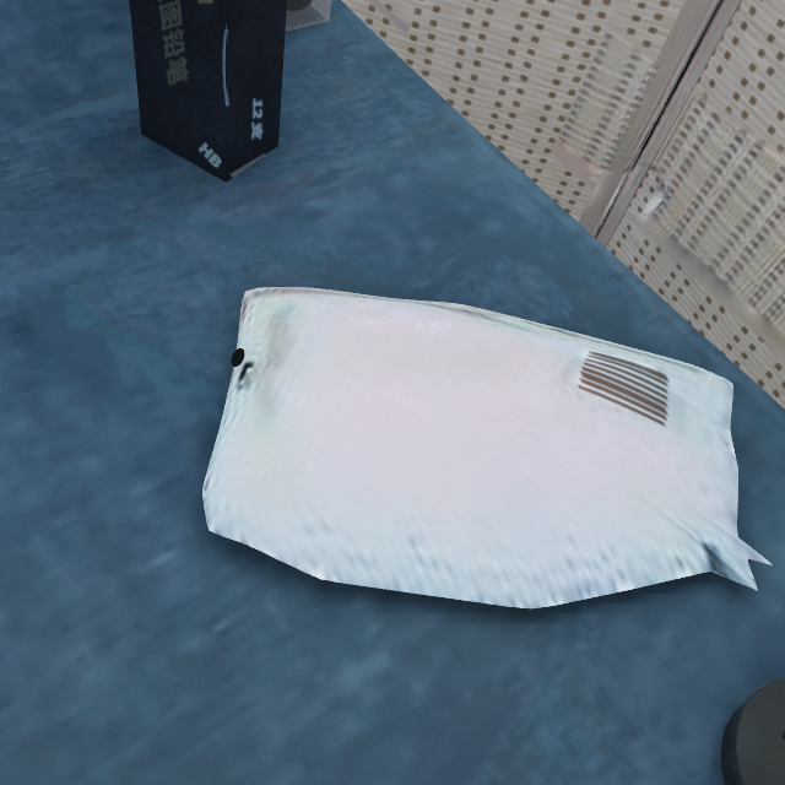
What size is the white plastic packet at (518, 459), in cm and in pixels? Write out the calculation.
Real span ≈ 17.9 cm
Endpoints: (222, 418), (738, 491)
Span in pixels = sqrt((738 - 222)^2 + (491 - 418)^2) = 521 px
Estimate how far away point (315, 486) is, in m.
0.232
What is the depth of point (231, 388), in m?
0.255
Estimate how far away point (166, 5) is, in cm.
28.2
